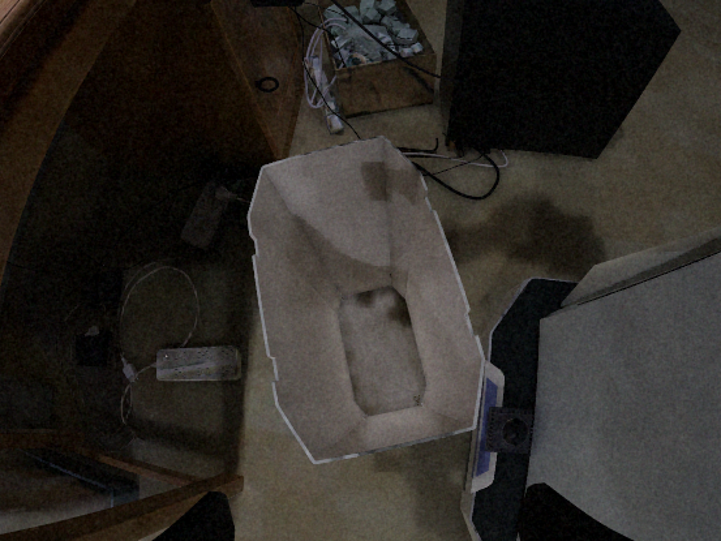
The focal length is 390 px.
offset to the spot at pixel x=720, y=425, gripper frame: 27 centimetres right; 4 centimetres down; 7 centimetres forward
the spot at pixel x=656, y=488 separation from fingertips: 30 centimetres
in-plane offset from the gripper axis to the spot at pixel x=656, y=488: 26 centimetres right; 12 centimetres down
